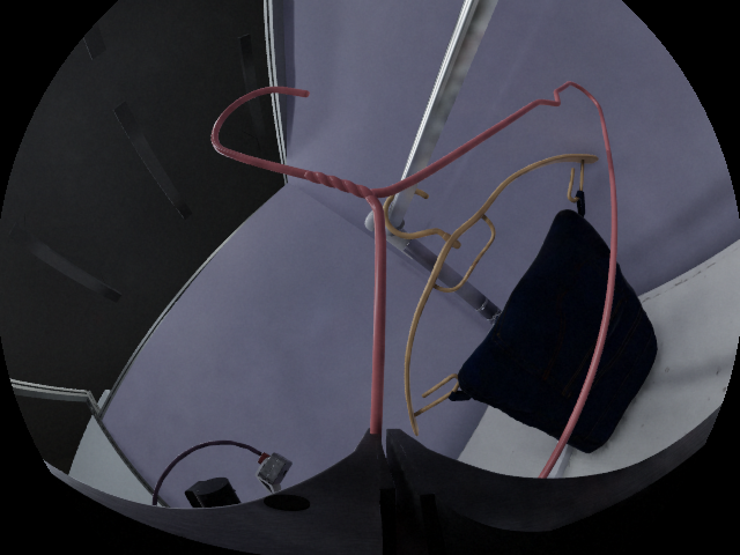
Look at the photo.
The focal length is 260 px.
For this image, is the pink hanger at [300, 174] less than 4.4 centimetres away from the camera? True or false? false
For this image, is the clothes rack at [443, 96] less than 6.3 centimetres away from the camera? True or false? false
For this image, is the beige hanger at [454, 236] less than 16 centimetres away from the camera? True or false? false
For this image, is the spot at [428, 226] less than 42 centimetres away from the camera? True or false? false
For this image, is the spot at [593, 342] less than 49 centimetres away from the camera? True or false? true
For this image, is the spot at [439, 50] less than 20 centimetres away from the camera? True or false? false
